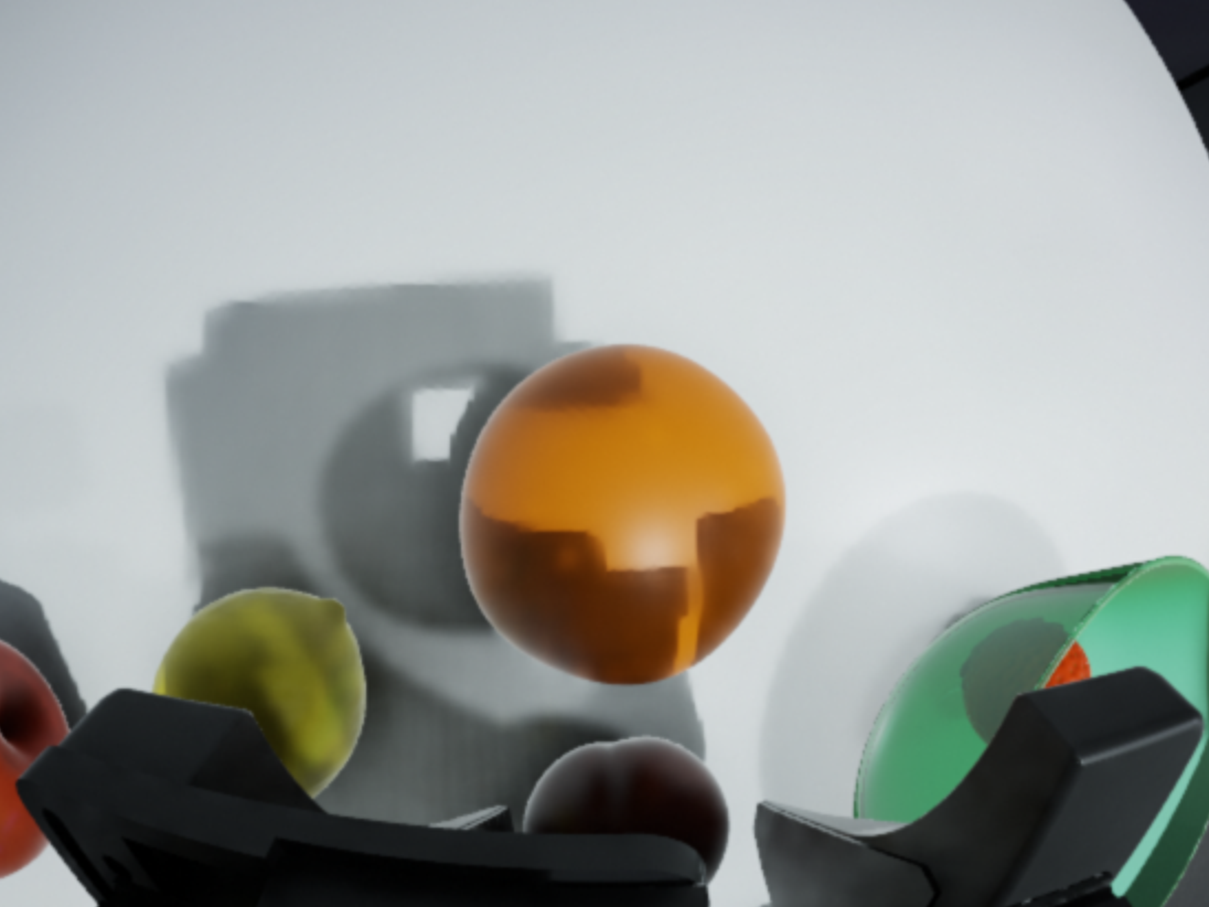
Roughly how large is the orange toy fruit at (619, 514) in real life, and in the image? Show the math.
Physical size ≈ 6.6 cm
Edges: (545, 664), (696, 361)
Apparent size = sqrt((696 - 545)^2 + (664 - 361)^2) = 339 px
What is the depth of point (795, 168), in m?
0.193
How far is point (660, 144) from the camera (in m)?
0.183
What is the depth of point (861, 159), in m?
0.200
